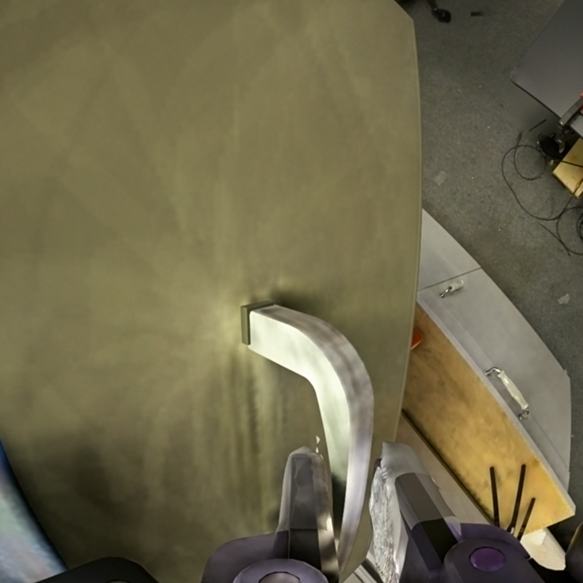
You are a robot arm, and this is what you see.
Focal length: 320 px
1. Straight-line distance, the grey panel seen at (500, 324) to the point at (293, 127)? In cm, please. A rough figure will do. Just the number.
101
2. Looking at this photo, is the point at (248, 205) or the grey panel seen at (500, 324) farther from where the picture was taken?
grey panel seen at (500, 324)
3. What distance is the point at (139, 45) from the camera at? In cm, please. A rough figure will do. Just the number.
4
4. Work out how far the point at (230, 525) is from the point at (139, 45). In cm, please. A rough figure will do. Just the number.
12
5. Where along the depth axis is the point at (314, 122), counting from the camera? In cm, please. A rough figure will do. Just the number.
8
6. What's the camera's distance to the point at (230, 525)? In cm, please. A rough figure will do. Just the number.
8
